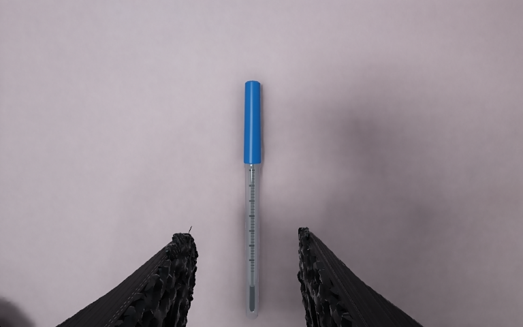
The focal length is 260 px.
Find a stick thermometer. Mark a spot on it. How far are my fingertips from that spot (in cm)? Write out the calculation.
Where the fingertips would meet: pixel (246, 244), depth ≈ 9.6 cm
Stick thermometer: pixel (252, 144), depth ≈ 13.1 cm
Ahead = object depth − fingertip depth = 13.1 − 9.6 = 3.5 cm
Right of the fingertips ≈ 0.1 cm
Down from the fingertips ≈ -3.9 cm
Straight-line distance = √(ahead² + right² + down²) = √(3.5² + 0.1² + (-3.9)²) = 5.2 cm
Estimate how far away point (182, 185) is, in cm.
14.2
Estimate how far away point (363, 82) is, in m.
0.136
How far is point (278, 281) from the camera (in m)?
0.148
